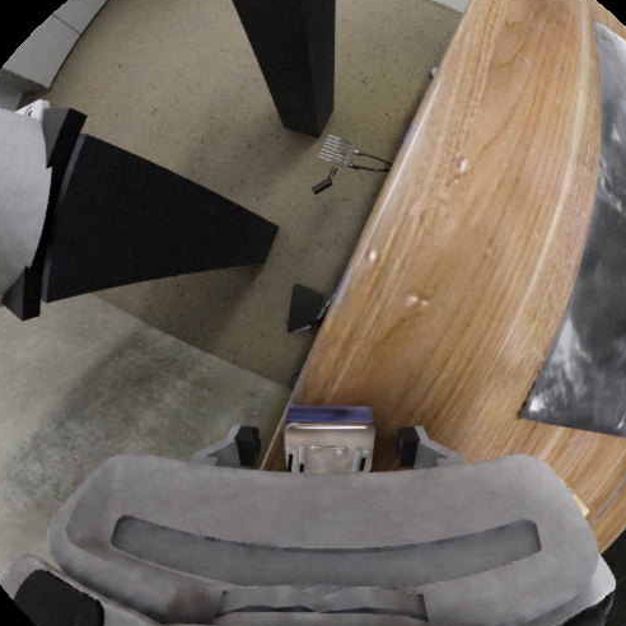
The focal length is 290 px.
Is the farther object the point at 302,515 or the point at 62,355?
the point at 62,355

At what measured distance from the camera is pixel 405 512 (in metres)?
0.077

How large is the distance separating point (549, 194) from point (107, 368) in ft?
3.329

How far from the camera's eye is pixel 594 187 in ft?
0.414

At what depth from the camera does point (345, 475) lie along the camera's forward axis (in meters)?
0.100

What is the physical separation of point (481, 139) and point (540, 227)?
66 millimetres

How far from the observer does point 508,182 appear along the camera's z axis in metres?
0.135

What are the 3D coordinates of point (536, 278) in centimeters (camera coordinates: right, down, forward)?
(14.1, -2.4, 14.5)

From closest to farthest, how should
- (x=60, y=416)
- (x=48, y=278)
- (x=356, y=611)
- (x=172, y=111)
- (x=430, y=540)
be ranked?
(x=356, y=611)
(x=430, y=540)
(x=48, y=278)
(x=60, y=416)
(x=172, y=111)

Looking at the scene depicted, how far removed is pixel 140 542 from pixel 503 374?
210mm

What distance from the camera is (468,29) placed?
11.2 cm

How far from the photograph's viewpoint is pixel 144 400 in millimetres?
693

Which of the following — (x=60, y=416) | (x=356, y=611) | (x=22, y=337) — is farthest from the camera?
(x=22, y=337)

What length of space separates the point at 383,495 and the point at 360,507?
10 millimetres

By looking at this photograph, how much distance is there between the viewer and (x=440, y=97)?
0.128 m

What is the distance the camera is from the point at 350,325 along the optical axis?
159 millimetres

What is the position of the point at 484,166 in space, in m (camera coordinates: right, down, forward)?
(0.099, -0.089, 0.135)

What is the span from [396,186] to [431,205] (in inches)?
0.88

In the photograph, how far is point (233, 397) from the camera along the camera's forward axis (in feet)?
2.950

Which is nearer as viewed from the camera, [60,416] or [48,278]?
[48,278]

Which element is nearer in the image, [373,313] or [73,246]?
[373,313]

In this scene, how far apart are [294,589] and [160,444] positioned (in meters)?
0.695

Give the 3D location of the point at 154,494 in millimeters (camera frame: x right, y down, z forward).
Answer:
(-61, 67, 83)
